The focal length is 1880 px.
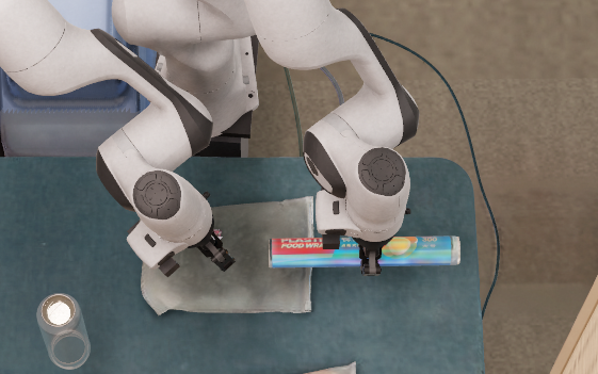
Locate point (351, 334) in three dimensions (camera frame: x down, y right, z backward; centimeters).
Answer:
(23.5, 8.4, -300.8)

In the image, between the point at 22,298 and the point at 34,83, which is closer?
the point at 34,83

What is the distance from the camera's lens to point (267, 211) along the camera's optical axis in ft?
10.074

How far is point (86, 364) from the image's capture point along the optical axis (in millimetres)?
2979

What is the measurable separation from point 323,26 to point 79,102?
35.05 inches

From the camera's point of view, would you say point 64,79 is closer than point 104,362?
Yes

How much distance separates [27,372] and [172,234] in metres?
0.420

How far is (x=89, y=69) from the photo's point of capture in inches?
102.16

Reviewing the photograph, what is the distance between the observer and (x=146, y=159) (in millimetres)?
2704

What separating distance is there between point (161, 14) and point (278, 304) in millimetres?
529

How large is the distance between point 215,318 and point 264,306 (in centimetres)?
8.1

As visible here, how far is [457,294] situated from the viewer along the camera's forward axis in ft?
9.964

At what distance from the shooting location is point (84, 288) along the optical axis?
9.936 ft

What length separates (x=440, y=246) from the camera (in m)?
2.941

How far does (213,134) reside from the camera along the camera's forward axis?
3.122 metres

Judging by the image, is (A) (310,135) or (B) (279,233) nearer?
(A) (310,135)

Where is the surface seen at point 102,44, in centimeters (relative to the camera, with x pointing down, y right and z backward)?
(-19.8, -27.2, -260.7)

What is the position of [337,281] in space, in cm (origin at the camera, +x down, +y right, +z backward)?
(15.4, 6.2, -304.1)

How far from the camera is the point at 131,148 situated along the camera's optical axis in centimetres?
270.3

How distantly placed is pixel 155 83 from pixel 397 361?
0.646 metres

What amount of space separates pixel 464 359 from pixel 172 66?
65.7cm
